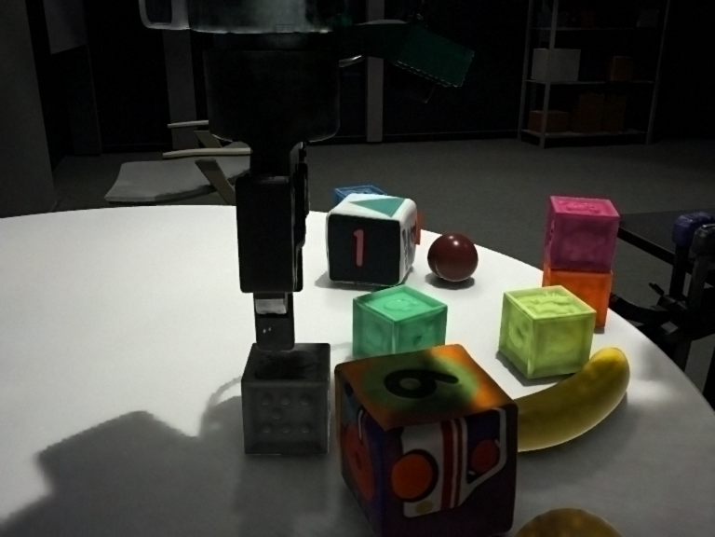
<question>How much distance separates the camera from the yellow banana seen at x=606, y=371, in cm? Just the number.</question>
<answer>47.3</answer>
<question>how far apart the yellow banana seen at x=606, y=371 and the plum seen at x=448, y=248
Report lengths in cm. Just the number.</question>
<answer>25.6</answer>
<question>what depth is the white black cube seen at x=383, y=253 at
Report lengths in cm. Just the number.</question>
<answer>68.4</answer>
